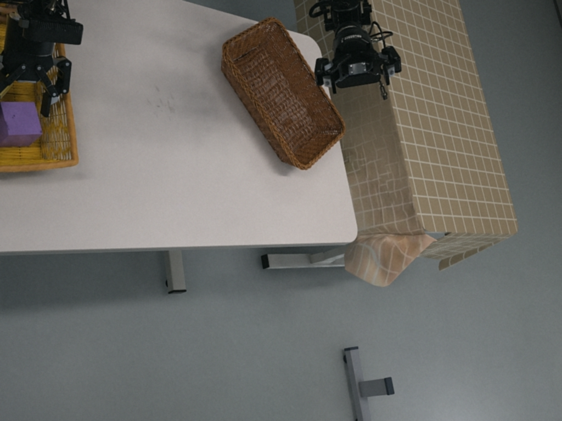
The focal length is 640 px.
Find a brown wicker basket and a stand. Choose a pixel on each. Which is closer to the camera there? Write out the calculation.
Brown wicker basket: pixel (291, 133), depth ≈ 159.2 cm
Stand: pixel (357, 381), depth ≈ 250.9 cm
Depths: 159.2 < 250.9
Closer: brown wicker basket
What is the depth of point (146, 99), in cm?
132.7
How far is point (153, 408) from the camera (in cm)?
195.7
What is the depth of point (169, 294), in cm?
208.6
